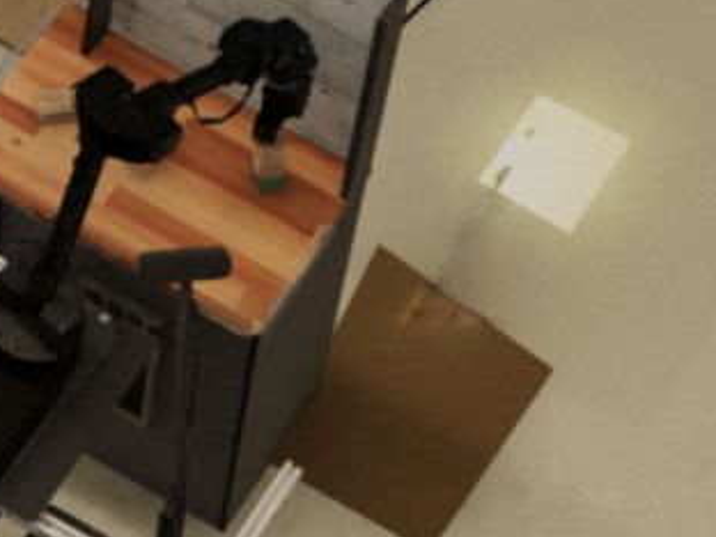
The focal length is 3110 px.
- What's the camera depth reading for the surface at (49, 375)? No need to be exact. Tell me briefly.
- Approximately 3.2 metres.
- What is the distance between the surface at (336, 299) and the surface at (203, 157), measured point to point? No need to be exact. Tell me briefly.
- approx 0.3 metres
- Quick sanity check: the surface at (203, 157) more than 2 metres out from the camera?
- yes
- Is the surface at (336, 299) at a shallower depth than the surface at (35, 460)?
- no
- If I drew a straight line from the surface at (35, 460) to the surface at (49, 375), how long would it be? No need to be exact. Tell me briefly.
- Somewhere around 0.1 metres.
- Give the depth of the surface at (294, 175) relative to the camera. No need to be exact. Tell me briefly.
- 3.5 metres from the camera.
